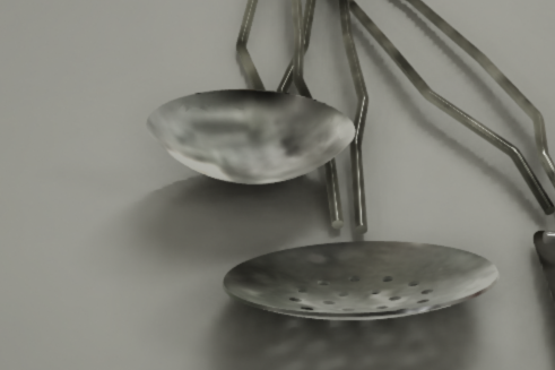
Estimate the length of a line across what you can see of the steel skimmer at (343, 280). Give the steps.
Physical span ≈ 4.6 cm
Edge pixels: (222, 280), (498, 280)
Span in pixels = 498 − 222 = 276 px
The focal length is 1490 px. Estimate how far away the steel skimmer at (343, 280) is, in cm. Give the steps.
Distance = focal length × physical span / span in pixels = 1490 × 4.6 / 276 = 24.8 cm
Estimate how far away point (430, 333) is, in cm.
25.7
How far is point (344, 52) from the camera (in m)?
0.33
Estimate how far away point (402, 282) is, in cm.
26.0
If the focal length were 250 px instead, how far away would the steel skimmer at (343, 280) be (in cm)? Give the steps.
Distance = focal length × physical span / span in pixels = 250 × 4.6 / 276 = 4.2 cm
